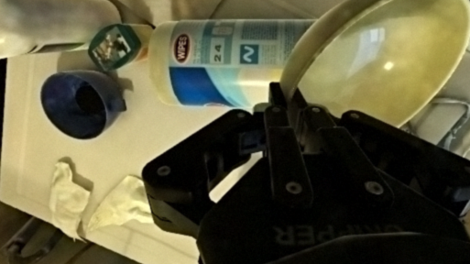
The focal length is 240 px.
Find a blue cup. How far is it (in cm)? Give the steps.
Location: (59, 93)
Edge pixels: (50, 121), (112, 80)
Size in the image = √((112 - 50)² + (121 - 80)²) = 74 px
True size ≈ 11.3 cm
Depth = focal length · true size / size in the image = 240 · 11.3 / 74 = 36.6 cm
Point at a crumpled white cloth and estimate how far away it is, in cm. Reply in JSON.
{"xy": [131, 192], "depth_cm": 44.2}
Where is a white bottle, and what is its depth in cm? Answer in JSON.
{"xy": [51, 16], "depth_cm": 25.3}
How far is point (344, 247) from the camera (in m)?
0.04
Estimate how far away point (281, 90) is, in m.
0.15
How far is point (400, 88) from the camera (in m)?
0.21
